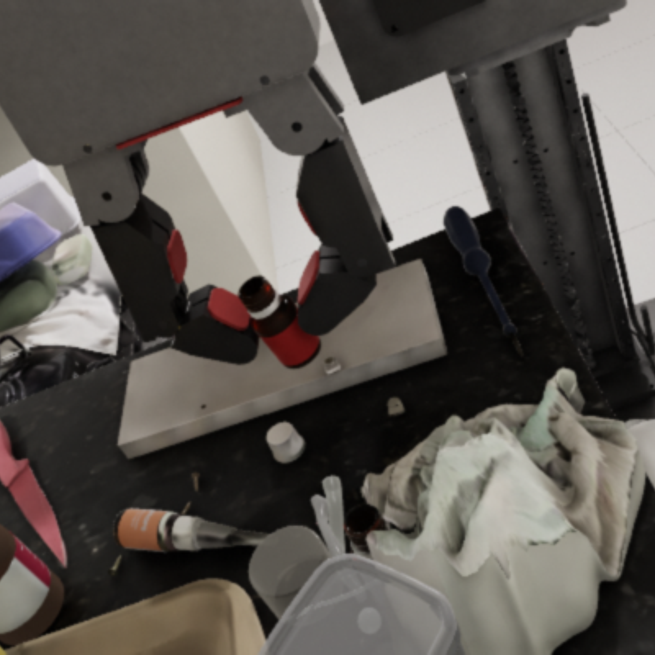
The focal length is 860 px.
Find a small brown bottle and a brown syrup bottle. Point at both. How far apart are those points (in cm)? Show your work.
Small brown bottle: at (300, 346), depth ≈ 56.7 cm
Brown syrup bottle: at (17, 583), depth ≈ 55.2 cm
Offset in the image plane ≈ 23.8 cm
Depth offset = 56.7 − 55.2 = 1.5 cm
Distance = √(offset in the image plane² + depth offset²) = √(23.8² + 1.5²) = 23.8 cm
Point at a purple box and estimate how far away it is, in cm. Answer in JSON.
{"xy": [13, 238], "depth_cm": 103.4}
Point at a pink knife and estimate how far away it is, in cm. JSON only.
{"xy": [27, 482], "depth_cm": 69.7}
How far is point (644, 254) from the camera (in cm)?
211.4
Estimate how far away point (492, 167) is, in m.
1.082
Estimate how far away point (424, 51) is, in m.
0.720
